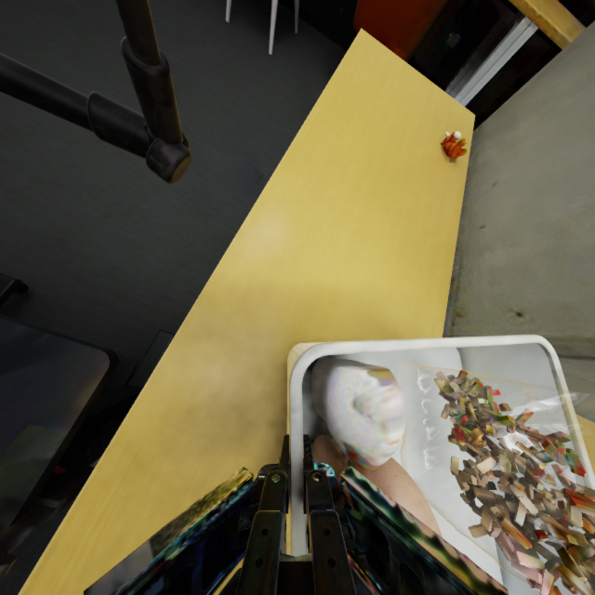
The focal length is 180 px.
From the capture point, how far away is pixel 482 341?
0.555ft

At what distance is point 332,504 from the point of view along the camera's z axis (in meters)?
0.08

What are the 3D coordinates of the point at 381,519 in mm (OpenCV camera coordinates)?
(36, 94, 76)

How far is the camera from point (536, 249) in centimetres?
30.0

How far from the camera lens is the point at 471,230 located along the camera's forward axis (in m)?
0.43

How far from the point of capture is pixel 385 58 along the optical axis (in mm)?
530

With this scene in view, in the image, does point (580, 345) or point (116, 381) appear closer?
point (580, 345)

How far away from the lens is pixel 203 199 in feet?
3.51

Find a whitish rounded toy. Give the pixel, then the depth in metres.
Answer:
[378, 416], 0.115 metres

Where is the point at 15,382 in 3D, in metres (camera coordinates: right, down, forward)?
(-0.321, 0.097, 0.203)

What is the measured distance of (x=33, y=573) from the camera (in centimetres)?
18.0

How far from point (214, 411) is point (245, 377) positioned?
57 mm

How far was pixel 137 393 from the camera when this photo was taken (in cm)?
68.8

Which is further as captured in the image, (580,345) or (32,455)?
(580,345)

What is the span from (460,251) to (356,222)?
0.921 feet

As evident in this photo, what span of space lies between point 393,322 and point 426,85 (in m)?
0.77

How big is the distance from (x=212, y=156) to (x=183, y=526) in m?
1.54

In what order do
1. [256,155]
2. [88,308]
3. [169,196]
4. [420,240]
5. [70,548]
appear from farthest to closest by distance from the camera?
[256,155], [169,196], [88,308], [420,240], [70,548]
